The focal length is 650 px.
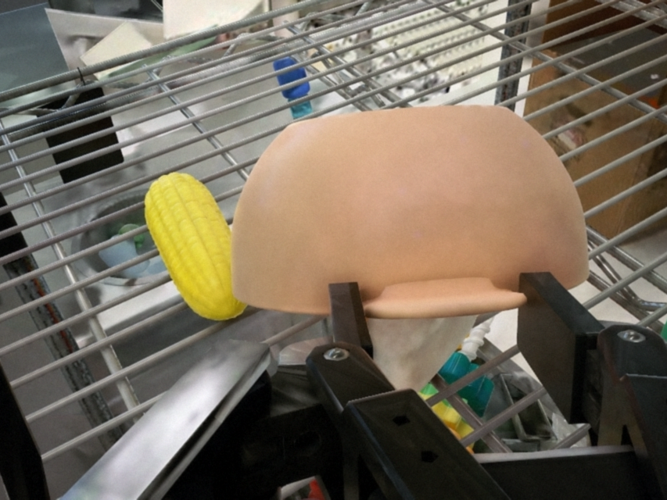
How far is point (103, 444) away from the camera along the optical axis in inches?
25.67

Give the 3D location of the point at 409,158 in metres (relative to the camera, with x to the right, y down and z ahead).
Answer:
(0.020, -0.024, 0.171)

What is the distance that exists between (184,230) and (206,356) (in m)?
0.168

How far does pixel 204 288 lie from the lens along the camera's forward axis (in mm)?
257

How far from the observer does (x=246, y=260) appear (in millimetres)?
193

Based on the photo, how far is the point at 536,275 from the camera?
16.1 centimetres

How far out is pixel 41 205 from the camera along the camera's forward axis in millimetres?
348

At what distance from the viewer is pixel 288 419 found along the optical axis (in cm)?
11.4

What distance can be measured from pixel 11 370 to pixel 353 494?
592 millimetres

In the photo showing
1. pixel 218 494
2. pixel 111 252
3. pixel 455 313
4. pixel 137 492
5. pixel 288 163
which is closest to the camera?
pixel 137 492

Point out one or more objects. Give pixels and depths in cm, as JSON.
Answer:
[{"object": "yellow toy corn", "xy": [173, 227], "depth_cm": 27.8}, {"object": "bowl", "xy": [464, 243], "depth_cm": 16.6}]

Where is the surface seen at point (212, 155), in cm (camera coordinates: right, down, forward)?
(-6.9, -5.4, 37.0)

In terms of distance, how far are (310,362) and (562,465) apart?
4.7cm

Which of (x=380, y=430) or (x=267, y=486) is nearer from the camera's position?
(x=380, y=430)

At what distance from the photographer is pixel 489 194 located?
0.557ft

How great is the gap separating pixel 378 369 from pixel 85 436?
0.166m

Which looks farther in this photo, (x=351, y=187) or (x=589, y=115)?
(x=589, y=115)

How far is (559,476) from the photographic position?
9.0 centimetres
